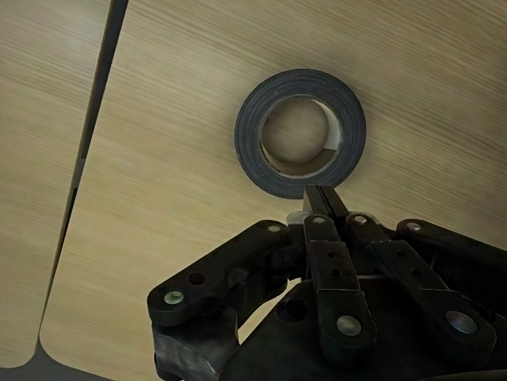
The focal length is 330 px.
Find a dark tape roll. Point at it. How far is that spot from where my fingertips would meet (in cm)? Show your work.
Where the fingertips would meet: at (316, 202), depth ≈ 17.3 cm
Dark tape roll: at (267, 98), depth ≈ 30.6 cm
Forward = object depth − fingertip depth = 30.6 − 17.3 = 13.3 cm
Right of the fingertips ≈ -2.0 cm
Down from the fingertips ≈ -9.2 cm
Distance = √(forward² + right² + down²) = √(13.3² + (-2.0)² + (-9.2)²) = 16.3 cm
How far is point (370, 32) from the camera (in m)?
0.333
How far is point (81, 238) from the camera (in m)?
0.408
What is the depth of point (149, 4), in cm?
32.4
